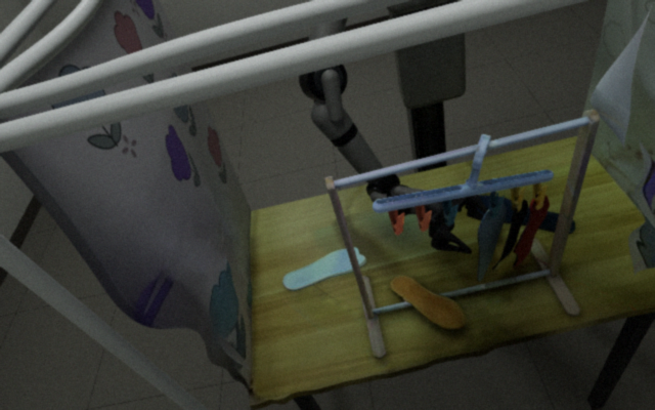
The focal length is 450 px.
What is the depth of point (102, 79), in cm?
42.5
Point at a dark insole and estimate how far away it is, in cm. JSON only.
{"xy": [515, 223], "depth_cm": 90.5}
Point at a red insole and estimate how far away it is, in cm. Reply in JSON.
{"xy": [540, 213], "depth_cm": 90.2}
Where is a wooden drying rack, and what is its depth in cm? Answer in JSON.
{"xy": [583, 156], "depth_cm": 74.7}
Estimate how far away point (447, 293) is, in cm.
102.9
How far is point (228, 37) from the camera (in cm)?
40.8
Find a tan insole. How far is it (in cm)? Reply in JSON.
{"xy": [430, 302], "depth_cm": 101.4}
